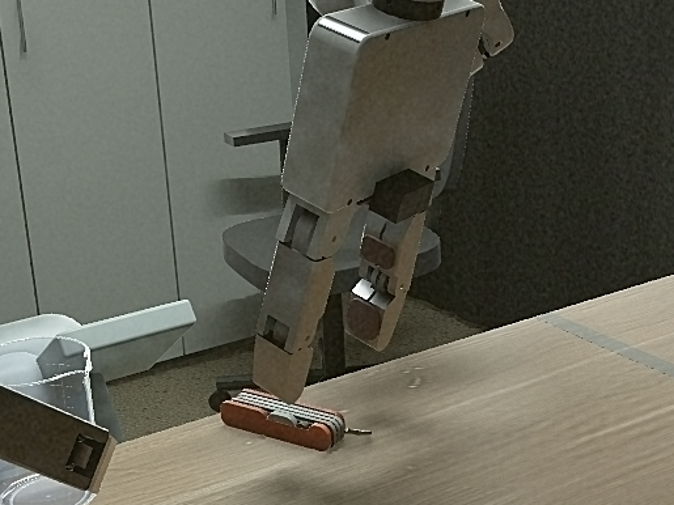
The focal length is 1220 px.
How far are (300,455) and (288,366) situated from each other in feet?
0.385

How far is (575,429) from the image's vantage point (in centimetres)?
98.3

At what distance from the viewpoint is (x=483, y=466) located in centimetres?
93.2

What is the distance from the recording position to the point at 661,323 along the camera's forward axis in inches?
46.46

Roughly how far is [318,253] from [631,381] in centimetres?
36.8

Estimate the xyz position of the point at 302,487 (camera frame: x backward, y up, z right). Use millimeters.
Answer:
(-913, -175, -26)

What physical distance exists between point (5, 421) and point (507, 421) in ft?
1.606

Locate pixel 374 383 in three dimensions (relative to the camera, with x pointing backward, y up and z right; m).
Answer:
(-1.081, -0.116, 0.033)

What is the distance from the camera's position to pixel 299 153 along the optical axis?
0.803m

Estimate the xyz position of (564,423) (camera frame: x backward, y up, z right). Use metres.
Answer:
(-0.994, -0.137, 0.181)

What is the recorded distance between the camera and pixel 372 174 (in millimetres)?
836

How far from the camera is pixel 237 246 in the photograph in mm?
2894

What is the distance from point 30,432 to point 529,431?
18.57 inches

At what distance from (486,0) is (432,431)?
1.139 feet

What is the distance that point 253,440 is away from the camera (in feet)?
3.242

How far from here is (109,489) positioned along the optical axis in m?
0.920

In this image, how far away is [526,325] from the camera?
46.96 inches
